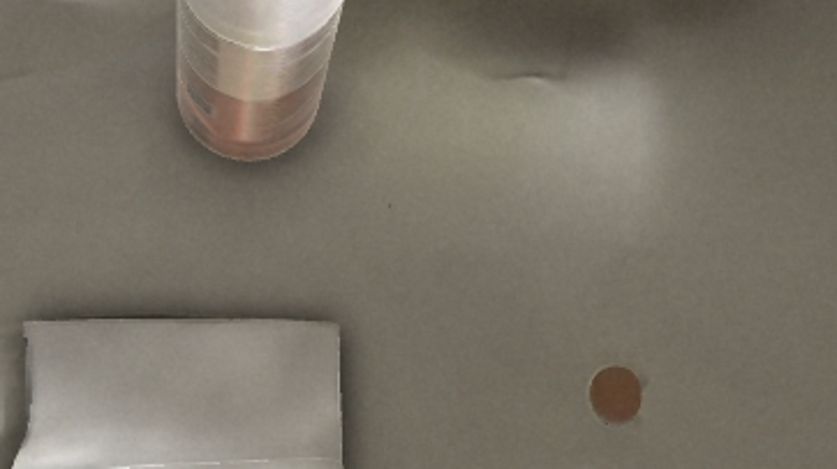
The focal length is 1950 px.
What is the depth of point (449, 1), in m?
0.67
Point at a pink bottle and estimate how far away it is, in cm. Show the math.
Pixel: (271, 100)
Edge pixels: (178, 68), (323, 82)
Size in the image = √((323 − 178)² + (82 − 68)²) = 146 px
Actual size ≈ 4.4 cm
Depth = focal length × actual size ÷ size in the image = 1950 × 4.4 ÷ 146 = 58.8 cm
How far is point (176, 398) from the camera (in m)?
0.60
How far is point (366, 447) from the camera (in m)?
0.61
